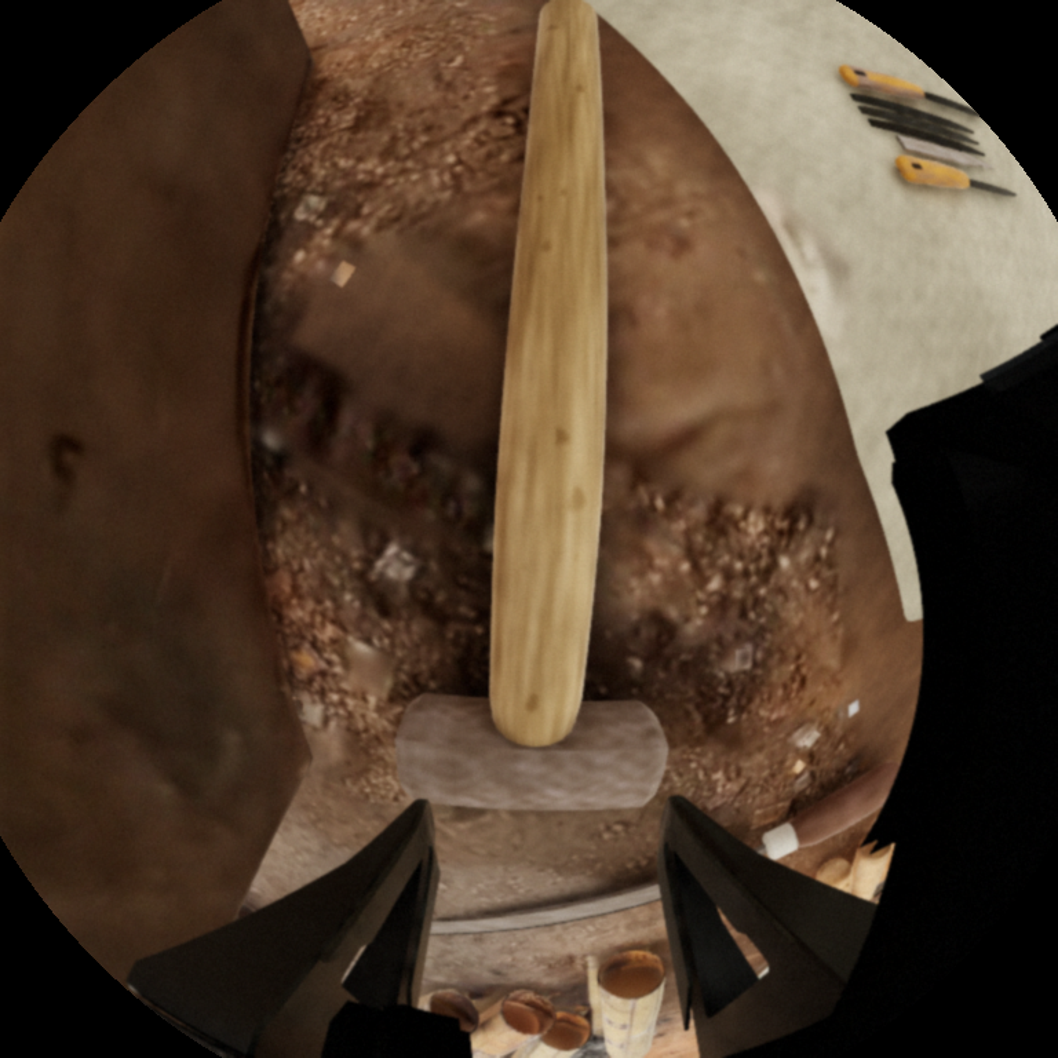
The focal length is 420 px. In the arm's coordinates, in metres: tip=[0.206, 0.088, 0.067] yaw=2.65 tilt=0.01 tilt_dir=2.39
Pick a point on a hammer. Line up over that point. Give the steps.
Hammer: pixel (568, 272)
Going straight down, the gripper lands at: (540, 724)
Offset right in the image ≈ 0.008 m
Offset up in the image ≈ 0.142 m
Image right, in the arm's axes = (cos(yaw), sin(yaw)) = (cos(2.65), sin(2.65)) = (-0.882, 0.472)
Image up, in the arm's axes = (-sin(yaw), cos(yaw)) = (-0.472, -0.882)
Move = offset right × image right + offset up × image up = 0.008 × (-0.882, 0.472) + 0.142 × (-0.472, -0.882) = (-0.074, -0.121) m
Goal = tip + move = (0.206, 0.088) + (-0.074, -0.121) = (0.132, -0.033) m
Length of the move = √((-0.074)² + (-0.121)²) = 0.142 m
Lined up before the move (within 0.02 m)? 0.142 ≥ 0.02, so no
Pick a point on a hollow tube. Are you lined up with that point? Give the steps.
Hollow tube: pixel (637, 988)
Going straight down, the gripper lands at: (540, 724)
Offset right in the image ≈ 0.098 m
Offset up in the image ≈ -0.378 m
Image right, in the arm's axes = (cos(yaw), sin(yaw)) = (cos(2.65), sin(2.65)) = (-0.882, 0.472)
Image up, in the arm's axes = (-sin(yaw), cos(yaw)) = (-0.472, -0.882)
Move = offset right × image right + offset up × image up = 0.098 × (-0.882, 0.472) + (-0.378) × (-0.472, -0.882) = (0.092, 0.380) m
Goal = tip + move = (0.206, 0.088) + (0.092, 0.380) = (0.298, 0.468) m
Length of the move = √(0.092² + 0.380²) = 0.391 m
Lined up (within 0.02 m)? 0.391 ≥ 0.02, so no
